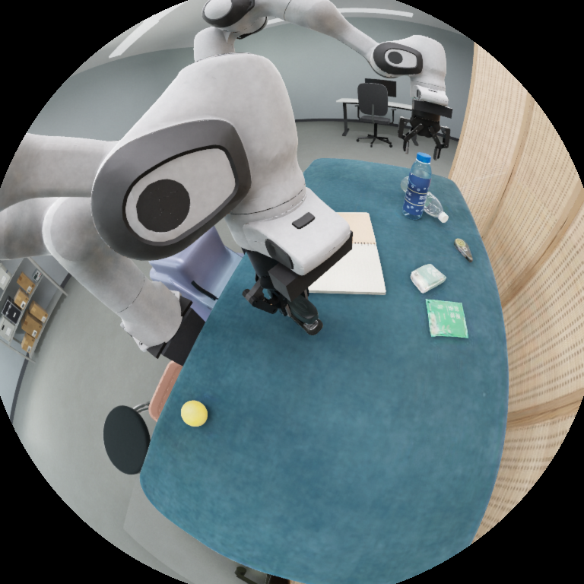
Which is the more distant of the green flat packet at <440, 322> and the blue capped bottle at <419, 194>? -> The blue capped bottle
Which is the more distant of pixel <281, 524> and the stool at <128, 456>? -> The stool at <128, 456>
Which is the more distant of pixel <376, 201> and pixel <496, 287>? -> Pixel <376, 201>
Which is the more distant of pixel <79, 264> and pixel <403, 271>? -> Pixel <403, 271>
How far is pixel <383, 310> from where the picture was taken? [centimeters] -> ~41.6 centimetres
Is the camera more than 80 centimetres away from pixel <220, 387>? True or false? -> False
